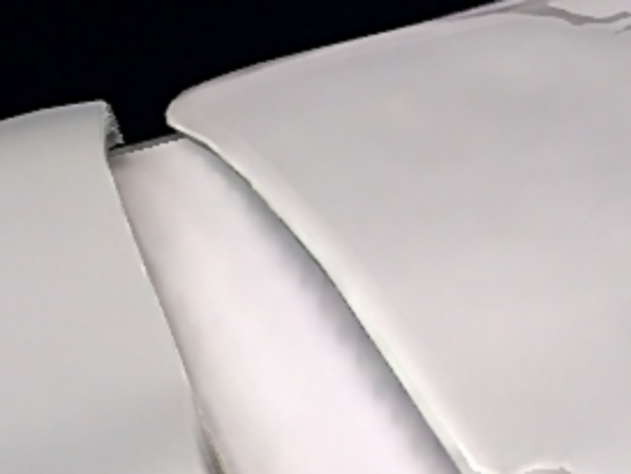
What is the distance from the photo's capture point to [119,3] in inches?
93.86

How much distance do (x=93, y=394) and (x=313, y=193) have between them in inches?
8.52

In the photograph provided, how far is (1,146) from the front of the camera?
42.89 inches

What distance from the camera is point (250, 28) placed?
2.36 m

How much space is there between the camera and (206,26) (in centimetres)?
235.8

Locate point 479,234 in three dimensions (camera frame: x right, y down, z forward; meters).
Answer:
(0.102, -0.001, 1.071)

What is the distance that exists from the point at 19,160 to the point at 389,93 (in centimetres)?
25.4

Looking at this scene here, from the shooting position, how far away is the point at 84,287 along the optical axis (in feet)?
3.31

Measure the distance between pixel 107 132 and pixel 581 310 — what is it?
0.34 meters

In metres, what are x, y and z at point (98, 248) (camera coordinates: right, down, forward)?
(-0.129, 0.007, 1.033)

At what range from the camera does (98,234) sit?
104.1 centimetres

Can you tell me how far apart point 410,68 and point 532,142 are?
0.11 m

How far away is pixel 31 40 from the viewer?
232.5 centimetres

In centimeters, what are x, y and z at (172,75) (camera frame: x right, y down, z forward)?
(-18.7, -21.1, 228.9)

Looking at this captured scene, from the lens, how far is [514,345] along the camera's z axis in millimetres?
1009

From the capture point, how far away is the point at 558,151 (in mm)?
1132
